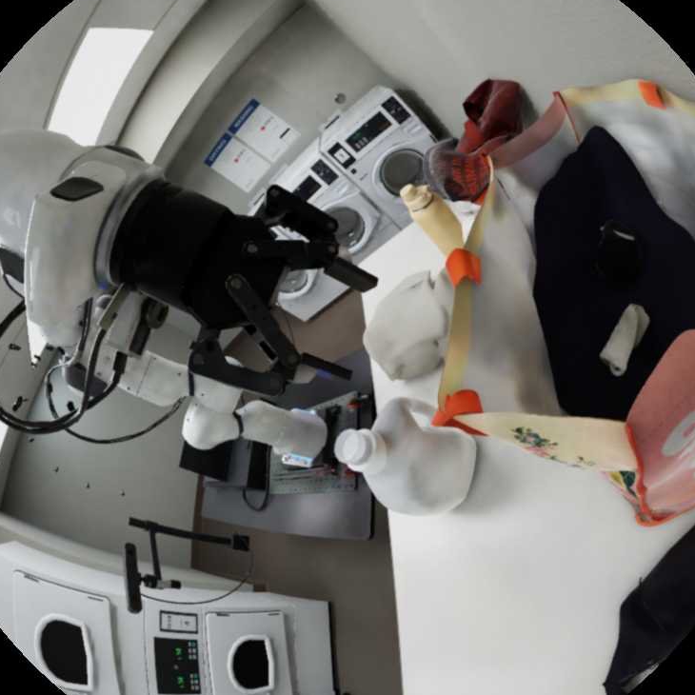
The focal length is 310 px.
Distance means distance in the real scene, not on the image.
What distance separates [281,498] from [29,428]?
95.5 cm

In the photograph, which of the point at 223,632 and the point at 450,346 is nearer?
the point at 450,346

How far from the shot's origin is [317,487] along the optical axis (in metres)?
0.86

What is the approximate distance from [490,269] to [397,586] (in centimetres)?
61.2

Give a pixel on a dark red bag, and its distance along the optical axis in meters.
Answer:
[501, 111], 0.500 meters

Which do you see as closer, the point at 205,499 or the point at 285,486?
the point at 285,486

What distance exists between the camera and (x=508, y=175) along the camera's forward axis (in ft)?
0.99

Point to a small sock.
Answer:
[628,323]

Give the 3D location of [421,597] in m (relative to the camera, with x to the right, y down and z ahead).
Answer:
(0.145, 0.488, 0.446)

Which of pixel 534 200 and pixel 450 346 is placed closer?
pixel 450 346

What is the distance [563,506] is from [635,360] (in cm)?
27.2

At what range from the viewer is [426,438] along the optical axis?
405 millimetres

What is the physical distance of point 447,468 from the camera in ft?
1.40

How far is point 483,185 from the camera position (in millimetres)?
525

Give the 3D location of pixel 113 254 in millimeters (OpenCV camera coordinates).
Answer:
(-129, -52, 129)

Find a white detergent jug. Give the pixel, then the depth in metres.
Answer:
(402, 460), 0.384 metres

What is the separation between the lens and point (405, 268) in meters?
0.95

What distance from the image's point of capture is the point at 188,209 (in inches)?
5.68

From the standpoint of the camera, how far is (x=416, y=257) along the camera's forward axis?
3.043 feet

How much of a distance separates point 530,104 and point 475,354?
26.71 inches
